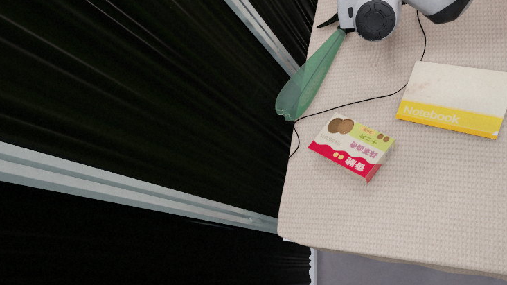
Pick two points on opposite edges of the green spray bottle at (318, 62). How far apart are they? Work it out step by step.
Physical size ≈ 28.5 cm
Edges: (283, 115), (341, 29)
Size in pixels = √((341 - 283)² + (115 - 29)²) = 104 px
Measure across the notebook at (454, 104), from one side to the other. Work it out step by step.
Physical size ≈ 15.4 cm
Edges: (449, 130), (462, 66)
Size in pixels = √((462 - 449)² + (130 - 66)²) = 65 px
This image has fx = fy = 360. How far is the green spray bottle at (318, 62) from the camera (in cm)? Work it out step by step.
Distance from the camera = focal length · physical size / size in pixels = 360 · 28.5 / 104 = 98.7 cm
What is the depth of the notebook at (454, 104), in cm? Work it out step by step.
Distance from the camera = focal length · physical size / size in pixels = 360 · 15.4 / 65 = 85.3 cm
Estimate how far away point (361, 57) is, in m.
0.94
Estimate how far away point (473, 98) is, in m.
0.78
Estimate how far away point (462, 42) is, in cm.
83.2
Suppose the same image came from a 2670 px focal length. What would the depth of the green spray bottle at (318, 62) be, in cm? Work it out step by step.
Distance from the camera = focal length · physical size / size in pixels = 2670 · 28.5 / 104 = 731.7 cm
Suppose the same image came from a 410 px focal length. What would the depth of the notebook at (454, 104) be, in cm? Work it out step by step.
Distance from the camera = focal length · physical size / size in pixels = 410 · 15.4 / 65 = 97.1 cm
